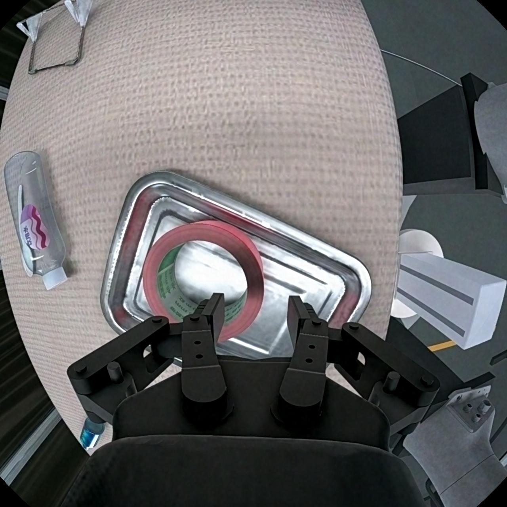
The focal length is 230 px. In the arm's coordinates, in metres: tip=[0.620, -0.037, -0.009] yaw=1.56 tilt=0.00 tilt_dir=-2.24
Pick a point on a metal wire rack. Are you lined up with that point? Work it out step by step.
Metal wire rack: at (72, 62)
Going straight down, the gripper lands at: (256, 295)
Gap right in the picture ≈ -0.260 m
Gap up in the picture ≈ 0.284 m
Picture right, in the arm's axes = (cos(yaw), sin(yaw)) = (cos(1.56), sin(1.56)) = (0.011, 1.000)
Picture up, in the arm's axes = (-sin(yaw), cos(yaw)) = (-1.000, 0.011)
Move = gap right · picture right + gap up · picture up = -0.260 · (0.011, 1.000) + 0.284 · (-1.000, 0.011) = (-0.287, -0.257) m
Target = tip + move = (0.620, -0.037) + (-0.287, -0.257) = (0.333, -0.294) m
Distance to move = √((-0.287)² + (-0.257)²) = 0.385 m
Lined up (within 0.02 m)? 0.385 ≥ 0.02, so no
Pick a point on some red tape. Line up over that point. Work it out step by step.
Red tape: at (173, 299)
Going straight down, the gripper lands at: (256, 295)
Gap right in the picture ≈ -0.077 m
Gap up in the picture ≈ -0.017 m
Picture right, in the arm's axes = (cos(yaw), sin(yaw)) = (cos(1.56), sin(1.56)) = (0.011, 1.000)
Picture up, in the arm's axes = (-sin(yaw), cos(yaw)) = (-1.000, 0.011)
Move = gap right · picture right + gap up · picture up = -0.077 · (0.011, 1.000) + (-0.017) · (-1.000, 0.011) = (0.016, -0.077) m
Target = tip + move = (0.620, -0.037) + (0.016, -0.077) = (0.636, -0.114) m
Distance to move = √(0.016² + (-0.077)²) = 0.079 m
Lined up already (within 0.02 m)? 0.079 ≥ 0.02, so no
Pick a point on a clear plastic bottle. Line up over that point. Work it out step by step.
Clear plastic bottle: at (30, 231)
Going straight down, the gripper lands at: (256, 295)
Gap right in the picture ≈ -0.248 m
Gap up in the picture ≈ 0.050 m
Picture right, in the arm's axes = (cos(yaw), sin(yaw)) = (cos(1.56), sin(1.56)) = (0.011, 1.000)
Picture up, in the arm's axes = (-sin(yaw), cos(yaw)) = (-1.000, 0.011)
Move = gap right · picture right + gap up · picture up = -0.248 · (0.011, 1.000) + 0.050 · (-1.000, 0.011) = (-0.053, -0.247) m
Target = tip + move = (0.620, -0.037) + (-0.053, -0.247) = (0.567, -0.284) m
Distance to move = √((-0.053)² + (-0.247)²) = 0.253 m
Lined up already (within 0.02 m)? 0.253 ≥ 0.02, so no
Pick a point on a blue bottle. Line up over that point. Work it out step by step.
Blue bottle: at (92, 433)
Going straight down, the gripper lands at: (256, 295)
Gap right in the picture ≈ -0.277 m
Gap up in the picture ≈ -0.299 m
Picture right, in the arm's axes = (cos(yaw), sin(yaw)) = (cos(1.56), sin(1.56)) = (0.011, 1.000)
Picture up, in the arm's axes = (-sin(yaw), cos(yaw)) = (-1.000, 0.011)
Move = gap right · picture right + gap up · picture up = -0.277 · (0.011, 1.000) + (-0.299) · (-1.000, 0.011) = (0.296, -0.280) m
Target = tip + move = (0.620, -0.037) + (0.296, -0.280) = (0.916, -0.317) m
Distance to move = √(0.296² + (-0.280)²) = 0.407 m
Lined up already (within 0.02 m)? 0.407 ≥ 0.02, so no
